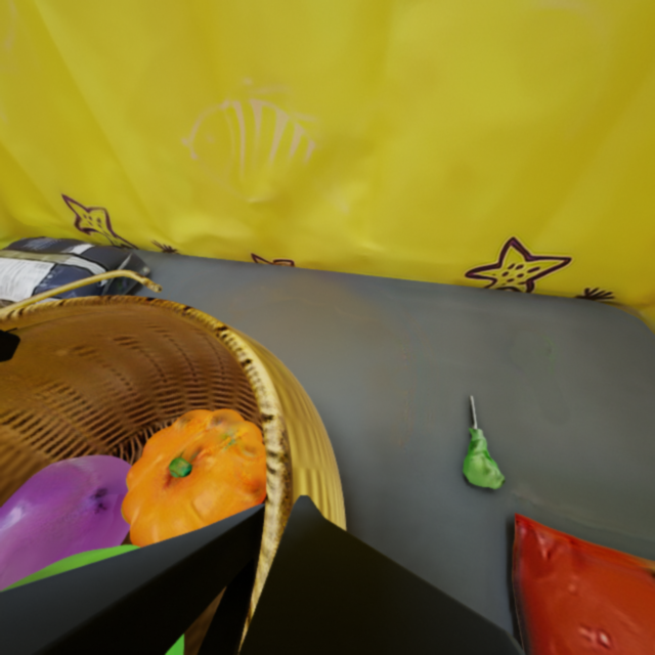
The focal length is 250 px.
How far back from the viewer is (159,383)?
214 mm

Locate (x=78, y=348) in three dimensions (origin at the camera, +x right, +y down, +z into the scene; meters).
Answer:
(-0.167, 0.014, 0.171)

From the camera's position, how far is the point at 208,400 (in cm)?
22.1

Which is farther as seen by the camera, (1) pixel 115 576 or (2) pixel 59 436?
(2) pixel 59 436

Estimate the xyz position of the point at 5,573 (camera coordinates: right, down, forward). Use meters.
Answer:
(-0.151, 0.115, 0.119)

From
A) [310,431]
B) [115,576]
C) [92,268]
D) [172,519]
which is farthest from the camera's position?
[92,268]

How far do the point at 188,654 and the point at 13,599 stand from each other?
0.640ft

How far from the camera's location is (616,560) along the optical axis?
157mm

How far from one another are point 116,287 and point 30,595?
42.2 cm

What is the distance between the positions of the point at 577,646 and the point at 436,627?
0.225m

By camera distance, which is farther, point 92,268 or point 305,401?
point 92,268

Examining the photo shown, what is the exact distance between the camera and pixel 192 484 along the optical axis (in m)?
0.138

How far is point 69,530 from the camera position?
0.443 feet

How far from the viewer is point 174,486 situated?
139 millimetres

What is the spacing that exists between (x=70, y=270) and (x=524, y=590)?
1.766ft

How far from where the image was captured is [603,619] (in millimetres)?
138

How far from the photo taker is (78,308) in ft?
0.434
